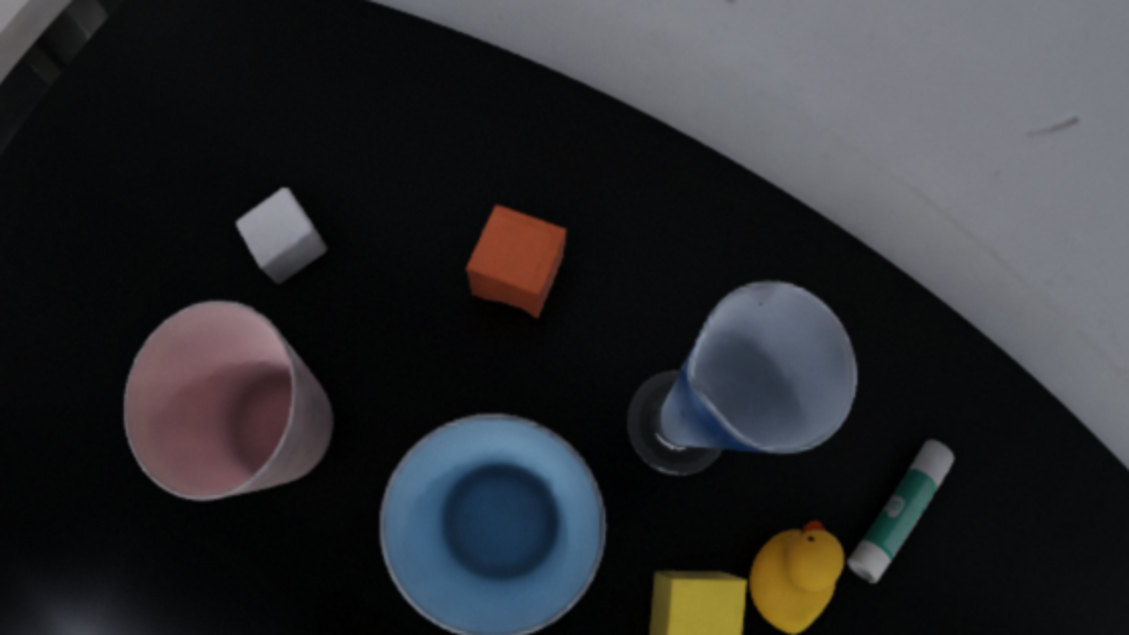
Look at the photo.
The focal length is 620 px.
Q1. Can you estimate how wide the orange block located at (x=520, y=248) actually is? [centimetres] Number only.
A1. 3.8

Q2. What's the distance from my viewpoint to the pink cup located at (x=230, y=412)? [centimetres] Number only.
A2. 28.8

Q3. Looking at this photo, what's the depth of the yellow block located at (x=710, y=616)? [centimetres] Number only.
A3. 24.4

